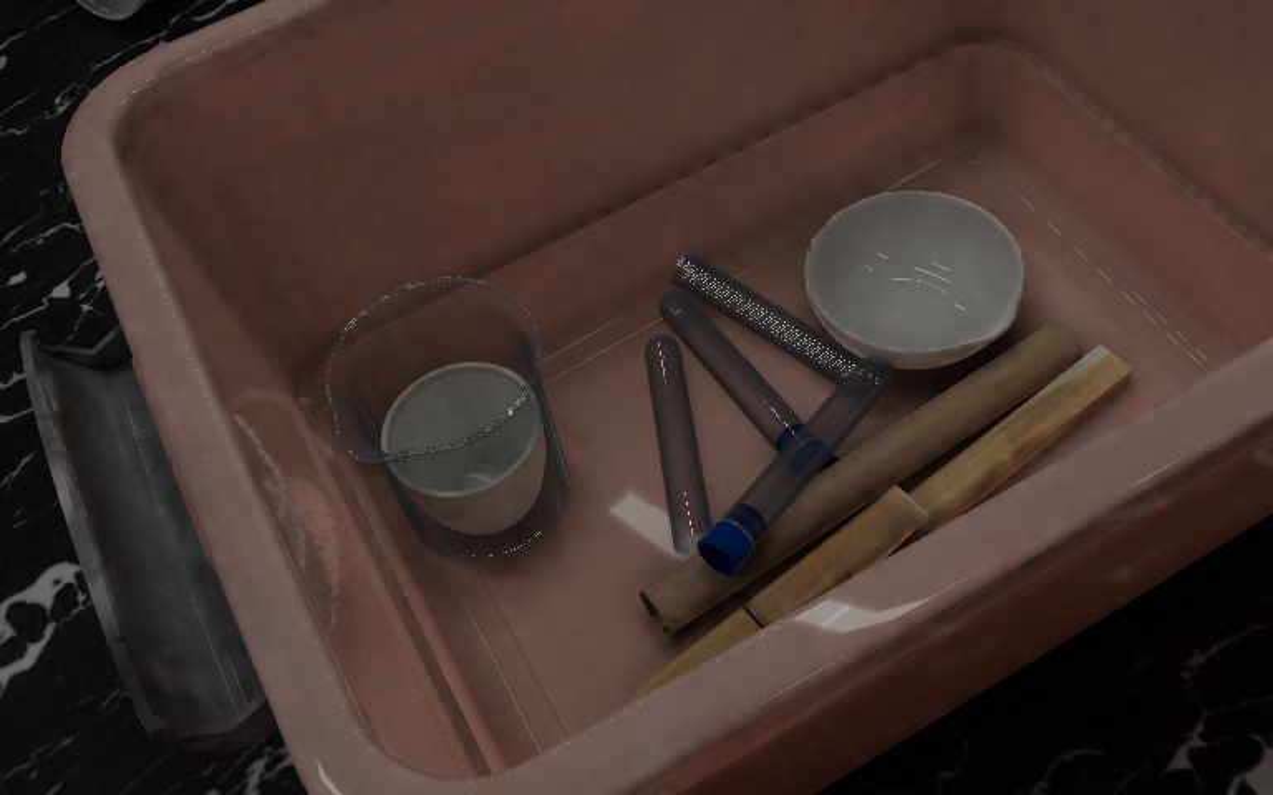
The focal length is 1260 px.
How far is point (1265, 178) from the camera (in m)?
0.34
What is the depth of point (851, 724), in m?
0.26
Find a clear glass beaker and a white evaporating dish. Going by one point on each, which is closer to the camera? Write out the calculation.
Clear glass beaker: pixel (473, 484), depth ≈ 33.2 cm
White evaporating dish: pixel (960, 280), depth ≈ 40.6 cm
Compare the depths: 33.2 < 40.6
Closer: clear glass beaker
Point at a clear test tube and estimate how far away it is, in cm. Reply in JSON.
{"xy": [682, 517], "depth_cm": 36.0}
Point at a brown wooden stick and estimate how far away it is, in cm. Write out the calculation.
Position in the image: (690, 577)
Opposite edges: (650, 615), (1073, 333)
Apparent size = √((1073 - 650)² + (615 - 333)²) = 508 px
Real size ≈ 15.2 cm
Distance = focal length · real size / apparent size = 1260 · 15.2 / 508 = 37.7 cm
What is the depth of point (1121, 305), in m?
0.40
